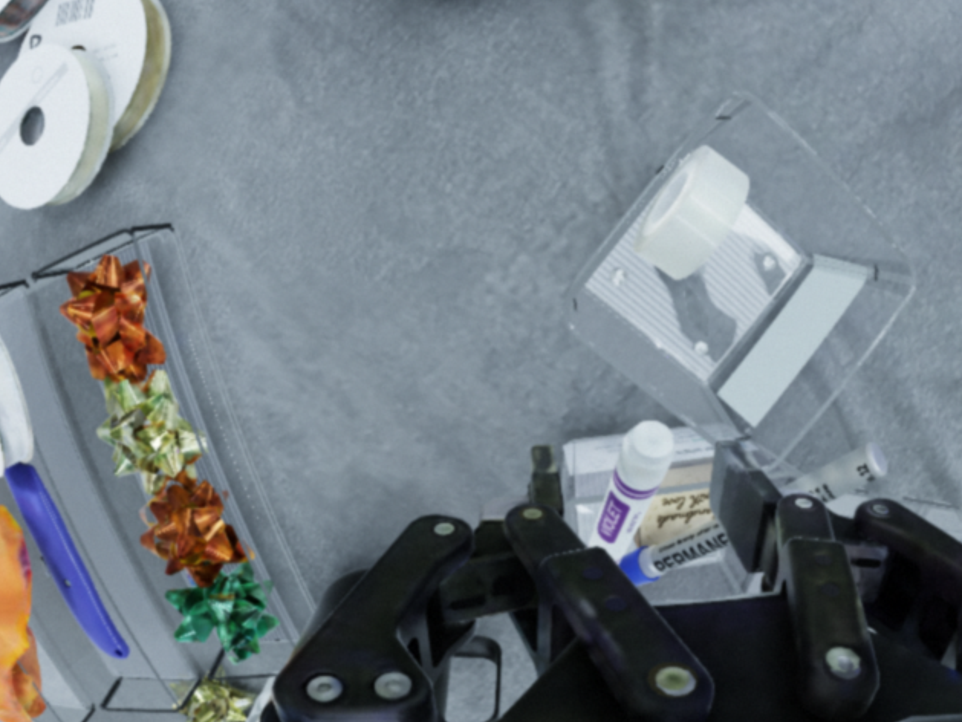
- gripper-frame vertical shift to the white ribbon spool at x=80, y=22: 191 mm up
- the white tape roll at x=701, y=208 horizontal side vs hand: Right
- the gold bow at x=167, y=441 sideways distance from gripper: 203 mm to the left
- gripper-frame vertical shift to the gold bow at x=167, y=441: 25 mm down
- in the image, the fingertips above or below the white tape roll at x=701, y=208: Below
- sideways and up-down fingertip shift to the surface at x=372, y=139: 101 mm to the left; 108 mm up
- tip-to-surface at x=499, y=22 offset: 44 mm to the left; 161 mm up; 108 mm forward
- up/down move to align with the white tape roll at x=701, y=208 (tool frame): 77 mm up
